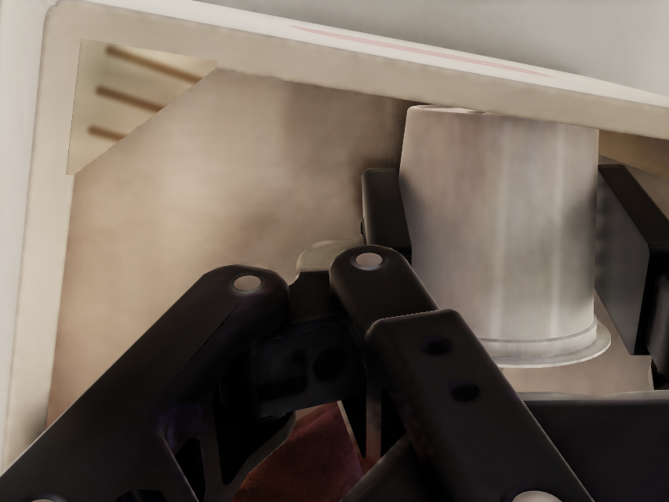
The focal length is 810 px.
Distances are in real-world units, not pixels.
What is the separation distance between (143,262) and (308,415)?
0.045 meters

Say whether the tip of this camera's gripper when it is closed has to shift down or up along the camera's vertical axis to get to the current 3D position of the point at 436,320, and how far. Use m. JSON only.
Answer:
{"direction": "down", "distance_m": 0.019}

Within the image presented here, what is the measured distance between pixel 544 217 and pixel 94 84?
0.087 metres

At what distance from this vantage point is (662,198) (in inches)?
6.63

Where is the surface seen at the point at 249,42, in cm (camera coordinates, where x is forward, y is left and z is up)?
(9.3, 1.0, 2.4)

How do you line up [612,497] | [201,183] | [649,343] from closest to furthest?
[612,497] < [649,343] < [201,183]

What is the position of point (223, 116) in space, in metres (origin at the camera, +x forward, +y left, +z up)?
(0.155, 0.021, 0.026)

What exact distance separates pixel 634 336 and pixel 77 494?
0.318 feet

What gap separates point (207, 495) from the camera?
0.352ft

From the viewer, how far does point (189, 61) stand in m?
0.091

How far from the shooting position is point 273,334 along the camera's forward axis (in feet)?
0.384

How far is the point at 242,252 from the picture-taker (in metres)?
0.167

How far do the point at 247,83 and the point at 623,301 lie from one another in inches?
3.14

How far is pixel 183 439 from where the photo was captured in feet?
0.322

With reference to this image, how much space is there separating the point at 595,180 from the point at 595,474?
0.080 m

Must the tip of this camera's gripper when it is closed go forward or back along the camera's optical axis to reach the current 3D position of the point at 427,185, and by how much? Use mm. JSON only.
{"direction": "back", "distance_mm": 18}

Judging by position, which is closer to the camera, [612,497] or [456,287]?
[612,497]

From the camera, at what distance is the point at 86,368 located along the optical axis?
16.1 cm

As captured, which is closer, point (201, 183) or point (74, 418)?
point (74, 418)

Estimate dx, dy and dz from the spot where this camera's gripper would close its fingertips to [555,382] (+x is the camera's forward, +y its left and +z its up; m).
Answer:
(0.024, -0.021, -0.041)

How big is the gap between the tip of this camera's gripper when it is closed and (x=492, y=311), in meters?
0.030

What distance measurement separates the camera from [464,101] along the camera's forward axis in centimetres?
10.8

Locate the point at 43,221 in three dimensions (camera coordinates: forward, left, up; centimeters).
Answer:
(9.0, 3.2, 0.3)

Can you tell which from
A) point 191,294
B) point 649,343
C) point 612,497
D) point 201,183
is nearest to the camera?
point 612,497

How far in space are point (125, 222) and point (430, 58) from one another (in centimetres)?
6.7

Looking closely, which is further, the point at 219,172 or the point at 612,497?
the point at 219,172

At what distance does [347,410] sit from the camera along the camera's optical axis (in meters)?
0.127
